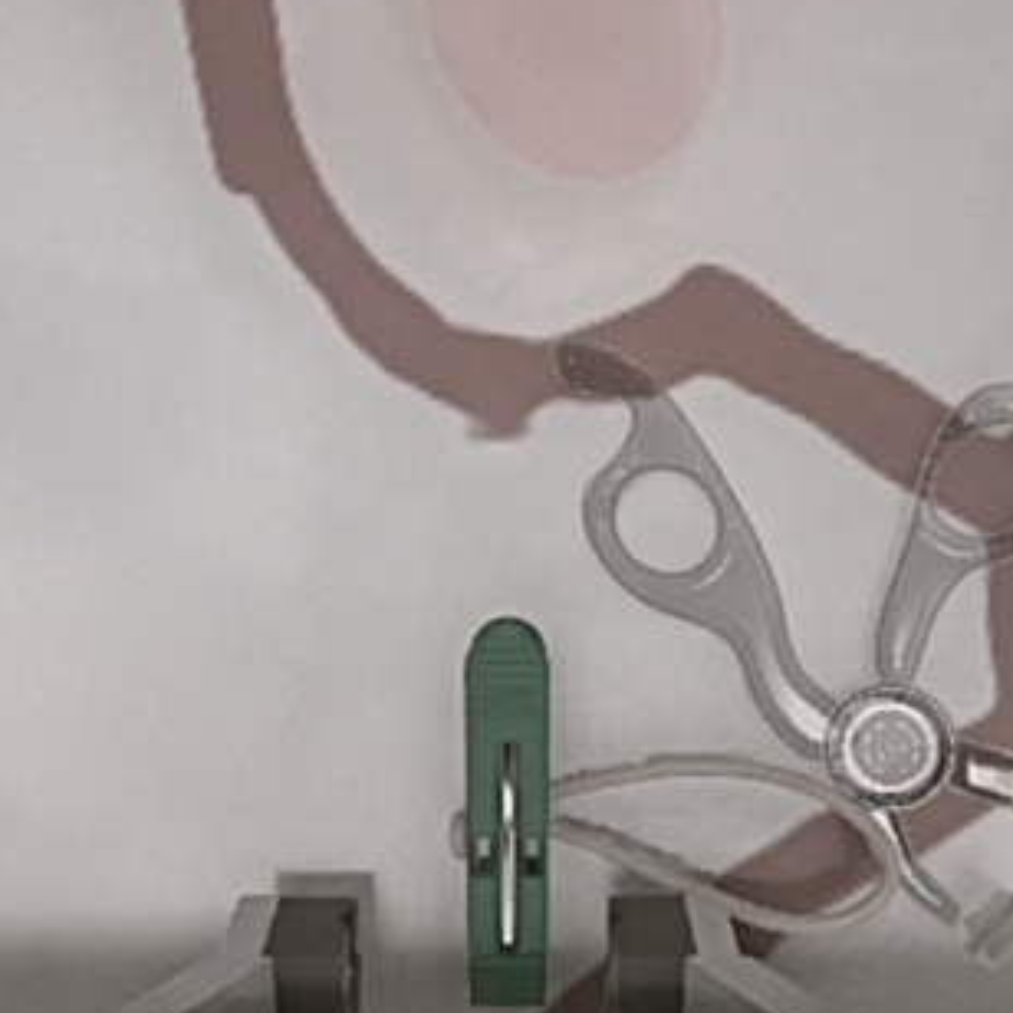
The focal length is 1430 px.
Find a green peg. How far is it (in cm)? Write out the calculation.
Position in the image: (501, 662)
Endpoints: (451, 819), (811, 777)
Size in pixels = sqrt((811 - 451)**2 + (819 - 777)**2) = 362 px
Actual size ~ 4.8 cm
Distance from the camera = focal length * actual size / size in pixels = 1430 * 4.8 / 362 = 19.0 cm
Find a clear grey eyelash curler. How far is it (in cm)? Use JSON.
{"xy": [879, 764], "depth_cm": 18.8}
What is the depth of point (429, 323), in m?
0.204
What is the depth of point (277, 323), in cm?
20.4
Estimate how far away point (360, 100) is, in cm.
20.4
